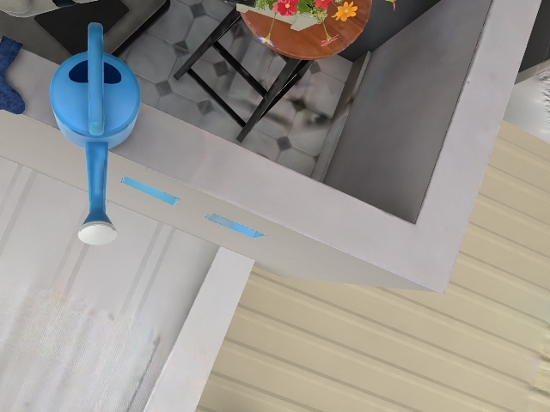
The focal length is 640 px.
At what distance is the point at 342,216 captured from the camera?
1.18 m

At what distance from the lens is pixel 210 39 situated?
1.60 metres

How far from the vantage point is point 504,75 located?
1295mm

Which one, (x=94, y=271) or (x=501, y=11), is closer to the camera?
(x=501, y=11)

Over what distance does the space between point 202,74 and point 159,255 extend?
576 millimetres

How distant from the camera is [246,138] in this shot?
6.534 ft

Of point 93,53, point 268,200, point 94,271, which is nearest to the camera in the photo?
point 93,53

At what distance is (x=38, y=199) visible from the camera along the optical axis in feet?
6.24

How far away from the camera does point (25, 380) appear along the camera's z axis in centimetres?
188.5

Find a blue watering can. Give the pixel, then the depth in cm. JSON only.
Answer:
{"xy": [94, 108], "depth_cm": 89.6}

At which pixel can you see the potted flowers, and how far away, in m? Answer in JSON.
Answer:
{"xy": [302, 18], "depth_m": 1.140}

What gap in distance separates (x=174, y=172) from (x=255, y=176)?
145 mm

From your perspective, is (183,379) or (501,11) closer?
(501,11)

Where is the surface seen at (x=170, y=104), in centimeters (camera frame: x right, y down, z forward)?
(-31.7, -30.9, 193.7)

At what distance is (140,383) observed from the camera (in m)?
1.98

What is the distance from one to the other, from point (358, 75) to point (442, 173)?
0.82 meters

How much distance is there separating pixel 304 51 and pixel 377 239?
1.379 feet

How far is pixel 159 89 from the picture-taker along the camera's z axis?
1931 mm

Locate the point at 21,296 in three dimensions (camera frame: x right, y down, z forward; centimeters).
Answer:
(-75.2, 26.9, 189.4)
